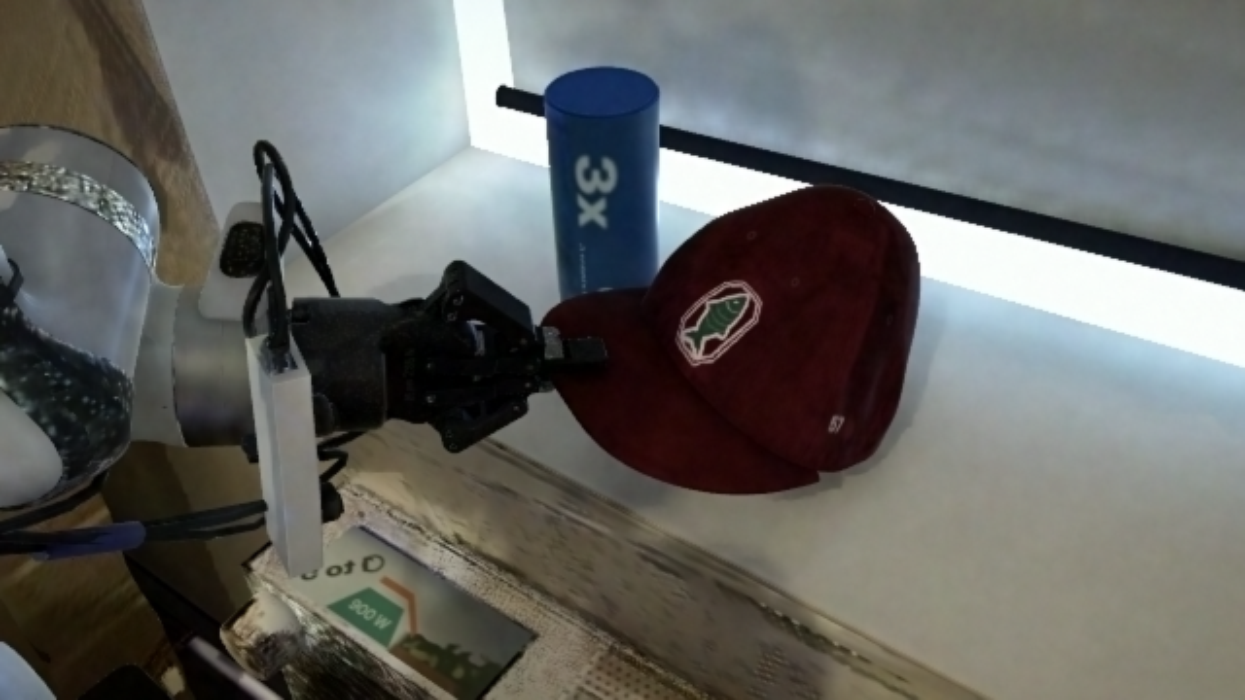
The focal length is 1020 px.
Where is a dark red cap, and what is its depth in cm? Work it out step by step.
Pixel: (722, 356)
Edge pixels: (691, 235), (820, 472)
Span in pixels = sqrt((820 - 691)**2 + (472 - 235)**2) = 270 px
Real span ~ 16.8 cm
Depth = focal length * real span / span in pixels = 1020 * 16.8 / 270 = 63.5 cm
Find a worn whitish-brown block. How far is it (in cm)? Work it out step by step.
Pixel: (261, 636)
Edge pixels: (239, 610), (289, 660)
Span in pixels = sqrt((289 - 239)**2 + (660 - 610)**2) = 71 px
Real span ~ 5.9 cm
Depth = focal length * real span / span in pixels = 1020 * 5.9 / 71 = 84.8 cm
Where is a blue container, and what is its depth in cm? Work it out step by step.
Pixel: (617, 255)
Edge pixels: (552, 201), (659, 197)
Span in pixels = sqrt((659 - 552)**2 + (201 - 197)**2) = 107 px
Real span ~ 7.4 cm
Depth = focal length * real span / span in pixels = 1020 * 7.4 / 107 = 70.5 cm
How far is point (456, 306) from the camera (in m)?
0.544
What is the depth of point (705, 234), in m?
0.646
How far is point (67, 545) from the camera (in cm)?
42.8
